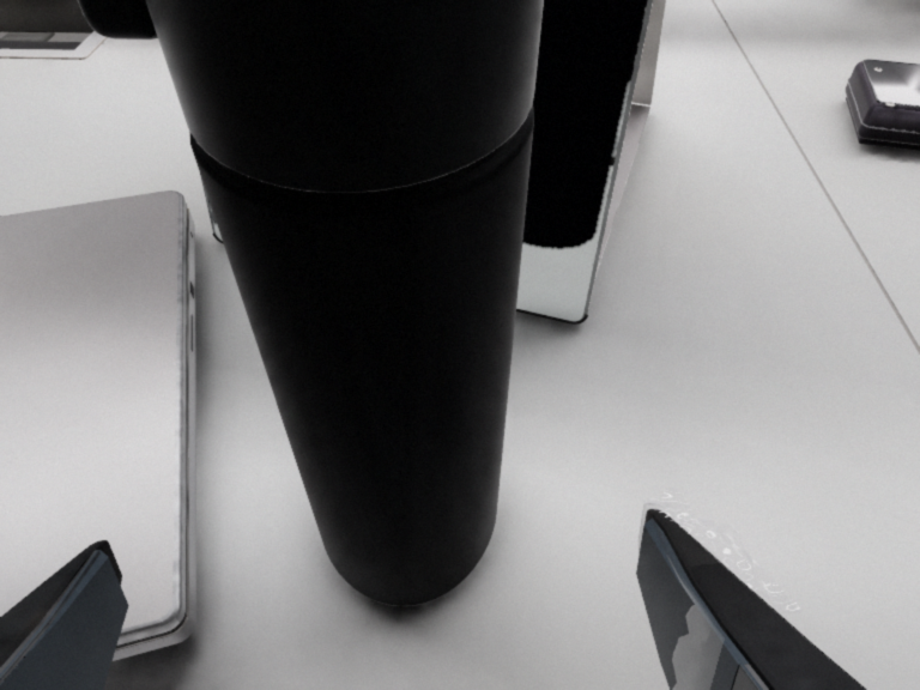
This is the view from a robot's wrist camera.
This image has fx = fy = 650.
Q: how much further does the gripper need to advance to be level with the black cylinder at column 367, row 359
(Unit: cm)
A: 3 cm.
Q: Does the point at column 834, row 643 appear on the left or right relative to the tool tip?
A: Right.
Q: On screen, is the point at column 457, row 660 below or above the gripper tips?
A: Below.
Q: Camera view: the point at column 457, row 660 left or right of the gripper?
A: Right.
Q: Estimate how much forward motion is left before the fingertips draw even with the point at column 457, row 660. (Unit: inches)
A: 2 in.
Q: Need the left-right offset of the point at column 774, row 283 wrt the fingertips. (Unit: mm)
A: 179 mm right.
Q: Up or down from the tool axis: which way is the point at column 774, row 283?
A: Down.
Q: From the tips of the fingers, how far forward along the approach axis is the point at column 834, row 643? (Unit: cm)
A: 5 cm.
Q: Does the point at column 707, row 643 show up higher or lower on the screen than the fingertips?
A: Lower.
